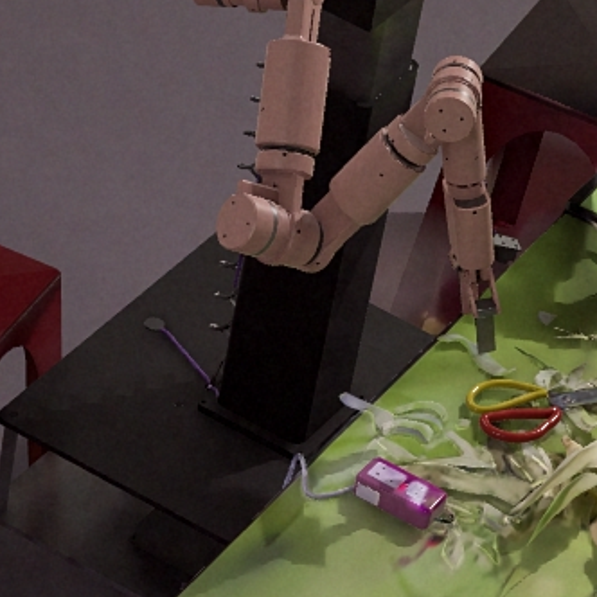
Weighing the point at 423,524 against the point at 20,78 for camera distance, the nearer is the point at 423,524.
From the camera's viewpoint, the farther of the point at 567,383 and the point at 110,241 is the point at 110,241.
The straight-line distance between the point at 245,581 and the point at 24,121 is 2.2 m.
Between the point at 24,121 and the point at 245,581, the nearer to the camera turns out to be the point at 245,581.
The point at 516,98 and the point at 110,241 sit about 0.7 m from each other.
